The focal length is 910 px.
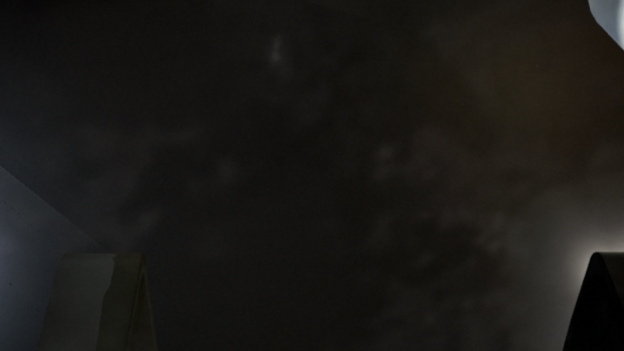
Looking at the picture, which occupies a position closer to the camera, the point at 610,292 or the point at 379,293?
the point at 610,292

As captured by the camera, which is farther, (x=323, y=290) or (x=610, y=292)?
(x=323, y=290)

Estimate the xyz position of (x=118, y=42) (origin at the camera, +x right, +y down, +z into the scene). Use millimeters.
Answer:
(-55, -38, 258)

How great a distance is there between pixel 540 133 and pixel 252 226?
0.321ft

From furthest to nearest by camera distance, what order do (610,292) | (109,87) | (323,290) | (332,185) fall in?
(323,290), (332,185), (109,87), (610,292)

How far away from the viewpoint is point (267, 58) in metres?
0.27

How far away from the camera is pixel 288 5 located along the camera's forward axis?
0.855ft

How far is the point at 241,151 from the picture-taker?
0.28 m

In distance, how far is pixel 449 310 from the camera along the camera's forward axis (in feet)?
1.08

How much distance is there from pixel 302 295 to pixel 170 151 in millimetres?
72

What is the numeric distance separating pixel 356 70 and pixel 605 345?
0.20 m

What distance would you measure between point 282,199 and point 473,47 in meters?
0.08

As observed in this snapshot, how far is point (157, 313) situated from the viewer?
0.31m

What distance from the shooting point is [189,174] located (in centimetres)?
28.3

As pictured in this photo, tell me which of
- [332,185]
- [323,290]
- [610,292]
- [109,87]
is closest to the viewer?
[610,292]

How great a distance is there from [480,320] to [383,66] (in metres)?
0.11

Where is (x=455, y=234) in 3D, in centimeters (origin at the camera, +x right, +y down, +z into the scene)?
(4.9, 2.0, 31.1)

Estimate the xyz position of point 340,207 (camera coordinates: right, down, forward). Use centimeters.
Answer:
(0.9, 1.0, 29.8)

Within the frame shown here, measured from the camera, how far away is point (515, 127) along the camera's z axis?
294 mm

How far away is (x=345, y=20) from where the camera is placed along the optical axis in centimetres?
26.6

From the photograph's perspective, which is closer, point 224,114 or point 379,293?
point 224,114

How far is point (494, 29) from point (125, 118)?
11.4 cm

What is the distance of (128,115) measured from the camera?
270 millimetres
